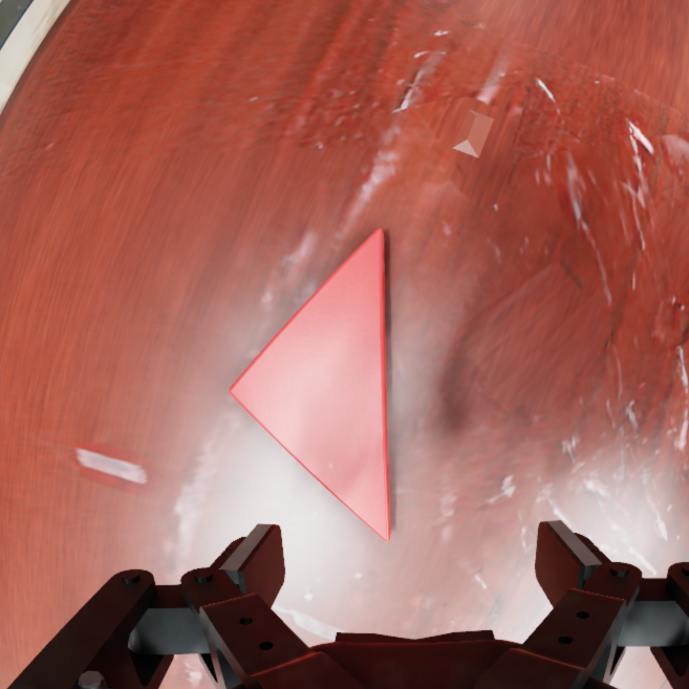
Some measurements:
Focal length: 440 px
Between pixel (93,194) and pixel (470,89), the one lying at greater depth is pixel (93,194).
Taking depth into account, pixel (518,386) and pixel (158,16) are 12 inches apart.
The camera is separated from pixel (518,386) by 7 inches.
